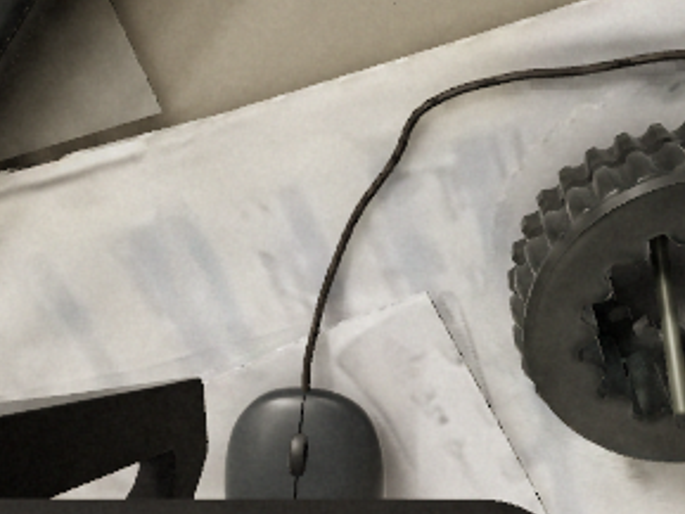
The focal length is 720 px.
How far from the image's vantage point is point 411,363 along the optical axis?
9.59 inches

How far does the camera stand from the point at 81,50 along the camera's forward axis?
0.218 meters

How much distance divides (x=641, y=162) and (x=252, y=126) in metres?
0.110

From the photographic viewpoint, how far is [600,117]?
0.198 m

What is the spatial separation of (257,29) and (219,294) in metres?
0.087

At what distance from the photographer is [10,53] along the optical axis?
8.34 inches

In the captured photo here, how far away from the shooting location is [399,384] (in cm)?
24.8

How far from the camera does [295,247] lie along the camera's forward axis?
0.233 meters

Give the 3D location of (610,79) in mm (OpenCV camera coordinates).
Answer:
(74, -50, 192)

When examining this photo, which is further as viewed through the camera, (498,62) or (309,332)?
(309,332)

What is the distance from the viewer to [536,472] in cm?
26.1

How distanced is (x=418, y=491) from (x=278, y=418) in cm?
6.5

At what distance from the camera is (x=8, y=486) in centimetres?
7.6

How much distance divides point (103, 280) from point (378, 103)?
11.0cm

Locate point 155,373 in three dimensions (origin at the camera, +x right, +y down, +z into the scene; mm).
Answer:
(-64, 40, 264)

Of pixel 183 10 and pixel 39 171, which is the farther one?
pixel 39 171

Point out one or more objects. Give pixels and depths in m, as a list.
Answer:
- dark gear ring (612, 209): 0.172 m
- silver metal pin (664, 271): 0.199 m
- black mouse cable (423, 107): 0.203 m

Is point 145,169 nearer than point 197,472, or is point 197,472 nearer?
point 197,472
